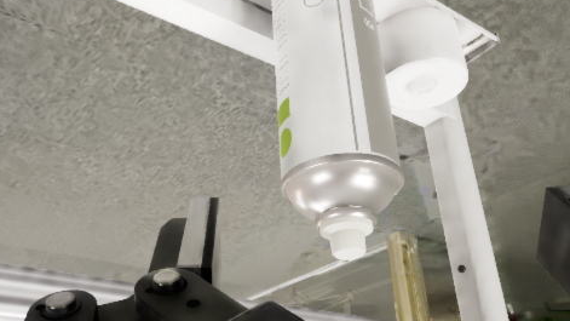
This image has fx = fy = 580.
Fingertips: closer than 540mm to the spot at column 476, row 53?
Yes
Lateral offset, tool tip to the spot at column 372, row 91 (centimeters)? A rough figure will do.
3 right
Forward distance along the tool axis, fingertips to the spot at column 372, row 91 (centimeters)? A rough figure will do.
15
